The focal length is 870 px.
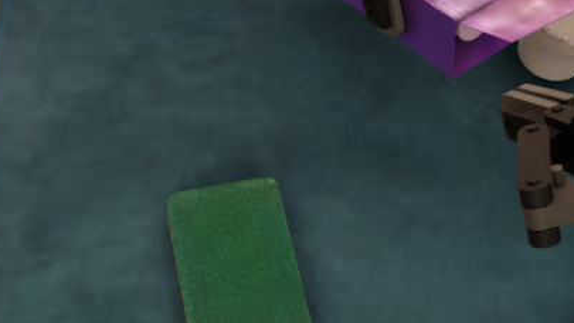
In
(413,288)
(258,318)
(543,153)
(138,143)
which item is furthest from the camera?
(138,143)

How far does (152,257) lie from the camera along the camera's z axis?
53.1 cm

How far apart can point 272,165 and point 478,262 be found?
5.73 inches

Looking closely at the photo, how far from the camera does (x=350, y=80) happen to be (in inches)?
23.74

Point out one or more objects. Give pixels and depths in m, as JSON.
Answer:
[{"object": "small off-white jar", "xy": [542, 58], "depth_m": 0.594}]

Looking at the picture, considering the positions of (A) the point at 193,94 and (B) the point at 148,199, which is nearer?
(B) the point at 148,199

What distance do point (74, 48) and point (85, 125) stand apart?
63mm

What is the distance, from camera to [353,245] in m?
0.541

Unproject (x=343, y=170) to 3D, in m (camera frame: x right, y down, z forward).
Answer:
(0.037, 0.006, 0.567)

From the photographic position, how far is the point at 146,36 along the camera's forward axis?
61.3cm

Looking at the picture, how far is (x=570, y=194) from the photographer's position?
0.309 meters

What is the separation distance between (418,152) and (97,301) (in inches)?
9.01

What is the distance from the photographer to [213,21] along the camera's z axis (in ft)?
2.039

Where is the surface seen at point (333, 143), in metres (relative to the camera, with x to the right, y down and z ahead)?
(0.031, -0.012, 0.577)

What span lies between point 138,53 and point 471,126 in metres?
0.235

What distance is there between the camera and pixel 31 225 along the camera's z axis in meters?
0.537

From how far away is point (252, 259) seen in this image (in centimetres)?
50.2

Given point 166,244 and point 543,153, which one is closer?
point 543,153
